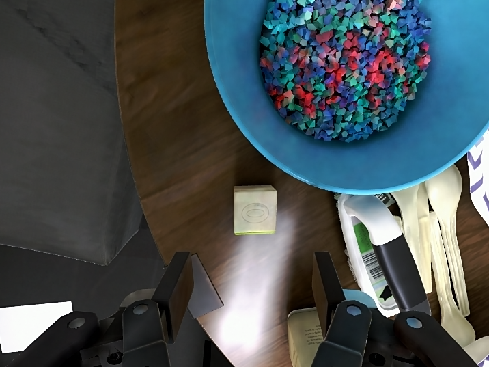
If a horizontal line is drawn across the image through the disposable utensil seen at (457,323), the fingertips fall above it.
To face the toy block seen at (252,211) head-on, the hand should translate 0.3 cm to the left and 0.5 cm up.
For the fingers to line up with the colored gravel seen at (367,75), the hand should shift 7.6 cm to the right.
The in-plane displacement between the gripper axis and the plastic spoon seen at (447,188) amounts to 14.5 cm to the right and 1.1 cm up.
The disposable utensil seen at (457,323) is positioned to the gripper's right.
